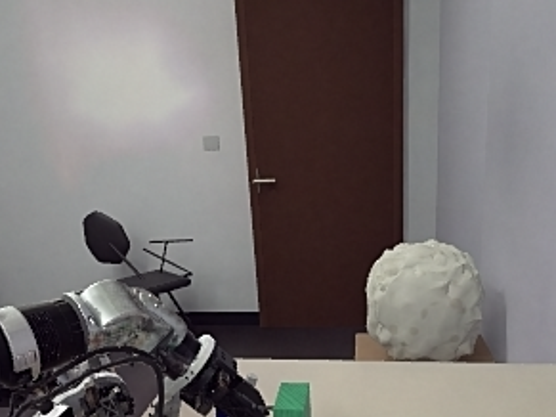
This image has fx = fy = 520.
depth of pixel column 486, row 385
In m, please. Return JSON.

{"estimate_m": 0.94}

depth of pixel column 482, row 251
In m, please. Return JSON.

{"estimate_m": 1.84}

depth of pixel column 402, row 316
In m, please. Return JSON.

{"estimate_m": 1.49}

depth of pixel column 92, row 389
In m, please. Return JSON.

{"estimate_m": 0.61}

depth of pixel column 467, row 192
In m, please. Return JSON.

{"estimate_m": 2.13}

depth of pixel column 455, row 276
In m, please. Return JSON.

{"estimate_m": 1.46}

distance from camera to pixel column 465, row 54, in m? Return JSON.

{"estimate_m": 2.20}

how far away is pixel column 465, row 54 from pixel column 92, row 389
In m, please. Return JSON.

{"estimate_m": 2.04}

